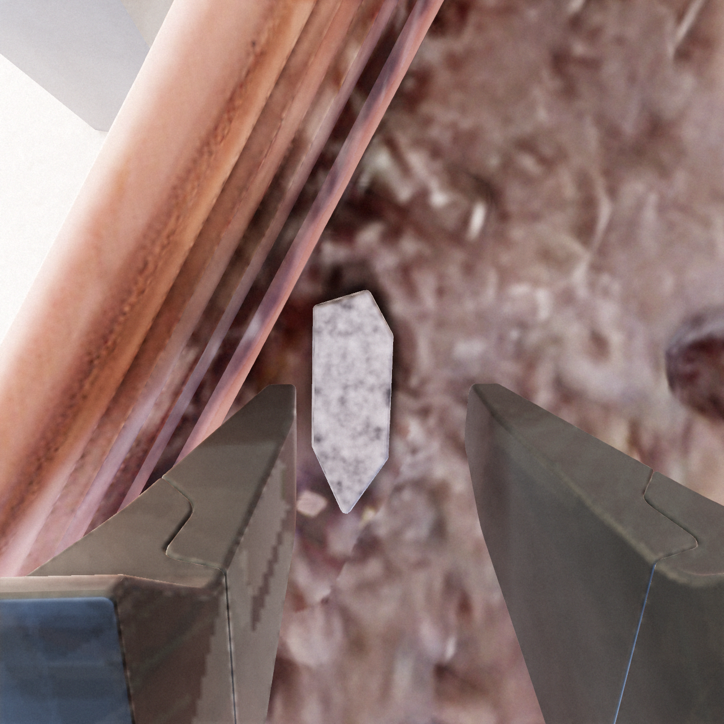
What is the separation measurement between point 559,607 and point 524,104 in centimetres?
8.9

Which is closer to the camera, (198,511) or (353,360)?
(198,511)

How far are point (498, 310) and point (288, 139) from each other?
52 millimetres

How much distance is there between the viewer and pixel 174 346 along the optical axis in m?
0.099

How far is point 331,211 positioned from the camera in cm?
14.6

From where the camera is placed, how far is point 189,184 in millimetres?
81

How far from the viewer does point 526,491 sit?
0.287ft

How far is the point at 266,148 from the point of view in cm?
9.3

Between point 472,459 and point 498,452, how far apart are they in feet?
0.045

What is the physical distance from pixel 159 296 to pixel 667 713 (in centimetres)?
6.7

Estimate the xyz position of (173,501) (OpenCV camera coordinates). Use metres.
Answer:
(-0.018, 0.013, 0.071)

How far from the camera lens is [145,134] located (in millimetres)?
78

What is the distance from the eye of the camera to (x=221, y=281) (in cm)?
10.6

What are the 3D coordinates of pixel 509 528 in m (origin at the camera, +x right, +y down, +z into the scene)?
(0.018, 0.021, 0.093)

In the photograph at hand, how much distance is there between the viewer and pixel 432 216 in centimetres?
13.5

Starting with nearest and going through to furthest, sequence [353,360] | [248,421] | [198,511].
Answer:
1. [198,511]
2. [248,421]
3. [353,360]

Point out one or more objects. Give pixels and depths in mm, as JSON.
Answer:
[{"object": "speckled grey shard", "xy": [355, 387], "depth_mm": 131}]

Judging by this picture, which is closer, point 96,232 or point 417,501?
point 96,232
